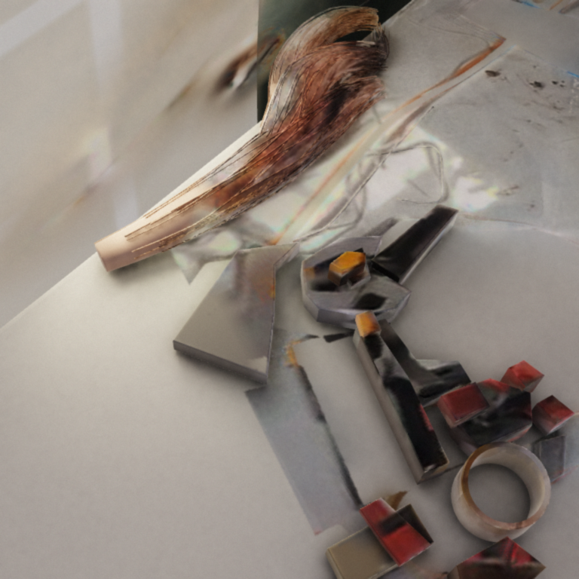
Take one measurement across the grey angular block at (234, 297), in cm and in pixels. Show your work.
True size ~ 11.3 cm
Opposite edges: (218, 366), (247, 248)
Size in pixels = sqrt((247 - 218)**2 + (366 - 248)**2) = 122 px
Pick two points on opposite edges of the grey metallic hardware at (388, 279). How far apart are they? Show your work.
True size ~ 7.4 cm
Opposite edges: (373, 236), (400, 312)
Size in pixels = sqrt((400 - 373)**2 + (312 - 236)**2) = 81 px
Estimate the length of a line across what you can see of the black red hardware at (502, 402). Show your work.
True size ~ 5.5 cm
Opposite edges: (492, 379), (517, 438)
Size in pixels = sqrt((517 - 492)**2 + (438 - 379)**2) = 64 px
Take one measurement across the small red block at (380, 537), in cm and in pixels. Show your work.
True size ~ 8.0 cm
Opposite edges: (331, 567), (417, 515)
Size in pixels = sqrt((417 - 331)**2 + (567 - 515)**2) = 100 px
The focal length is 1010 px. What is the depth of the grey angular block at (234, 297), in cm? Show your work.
Depth = focal length * true size / size in pixels = 1010 * 11.3 / 122 = 93.5 cm
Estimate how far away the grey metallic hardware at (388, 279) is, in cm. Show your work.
Depth = focal length * true size / size in pixels = 1010 * 7.4 / 81 = 92.3 cm
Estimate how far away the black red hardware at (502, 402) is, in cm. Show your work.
Depth = focal length * true size / size in pixels = 1010 * 5.5 / 64 = 86.8 cm
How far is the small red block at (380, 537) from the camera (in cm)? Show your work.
Depth = focal length * true size / size in pixels = 1010 * 8.0 / 100 = 80.8 cm
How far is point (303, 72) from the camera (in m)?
0.97
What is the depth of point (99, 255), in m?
0.92
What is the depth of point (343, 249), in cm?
91.0
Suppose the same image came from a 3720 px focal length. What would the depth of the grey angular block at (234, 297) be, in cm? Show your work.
Depth = focal length * true size / size in pixels = 3720 * 11.3 / 122 = 344.6 cm
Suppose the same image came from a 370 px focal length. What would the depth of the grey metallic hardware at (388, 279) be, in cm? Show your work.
Depth = focal length * true size / size in pixels = 370 * 7.4 / 81 = 33.8 cm
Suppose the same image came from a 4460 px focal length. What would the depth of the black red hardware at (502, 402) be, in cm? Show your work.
Depth = focal length * true size / size in pixels = 4460 * 5.5 / 64 = 383.3 cm
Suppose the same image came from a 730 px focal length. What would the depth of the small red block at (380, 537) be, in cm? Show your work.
Depth = focal length * true size / size in pixels = 730 * 8.0 / 100 = 58.4 cm
